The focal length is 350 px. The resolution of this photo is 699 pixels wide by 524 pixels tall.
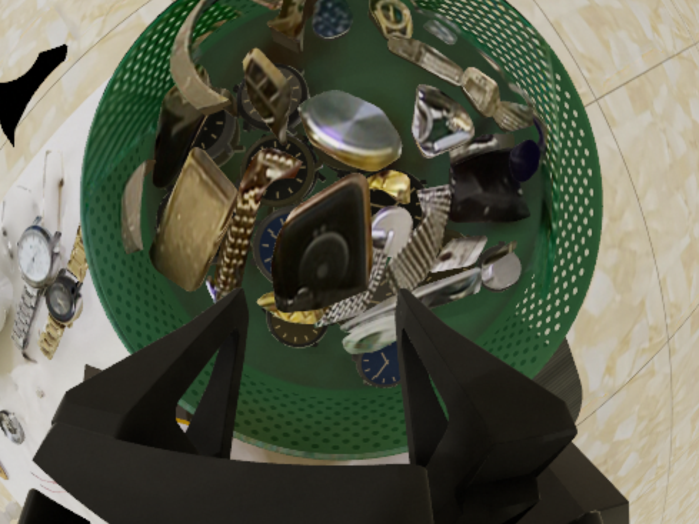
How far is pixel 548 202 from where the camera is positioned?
0.17 metres

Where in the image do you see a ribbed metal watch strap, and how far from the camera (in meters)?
[416, 247], 0.164 meters

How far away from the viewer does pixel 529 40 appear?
0.12 m

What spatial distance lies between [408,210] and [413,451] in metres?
0.11

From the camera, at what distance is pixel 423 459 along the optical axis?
0.301 feet

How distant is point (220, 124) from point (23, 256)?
0.513 feet

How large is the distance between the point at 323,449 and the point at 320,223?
9.9 centimetres

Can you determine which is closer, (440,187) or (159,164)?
(159,164)

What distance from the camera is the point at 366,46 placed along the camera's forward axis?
0.535 feet

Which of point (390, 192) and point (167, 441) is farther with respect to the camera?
point (390, 192)

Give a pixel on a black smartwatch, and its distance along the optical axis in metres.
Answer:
(326, 269), 0.146 metres

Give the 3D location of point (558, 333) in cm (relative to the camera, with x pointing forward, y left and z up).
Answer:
(13.4, -9.4, -3.1)

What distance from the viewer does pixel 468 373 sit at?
66 mm

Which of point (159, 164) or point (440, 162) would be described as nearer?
point (159, 164)

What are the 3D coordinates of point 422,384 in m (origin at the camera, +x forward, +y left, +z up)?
(0.105, -0.024, -0.039)

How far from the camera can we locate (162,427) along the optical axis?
59 mm

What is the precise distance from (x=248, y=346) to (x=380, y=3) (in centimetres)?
19.8

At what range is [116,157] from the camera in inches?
5.32

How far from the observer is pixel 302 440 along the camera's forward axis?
141 millimetres
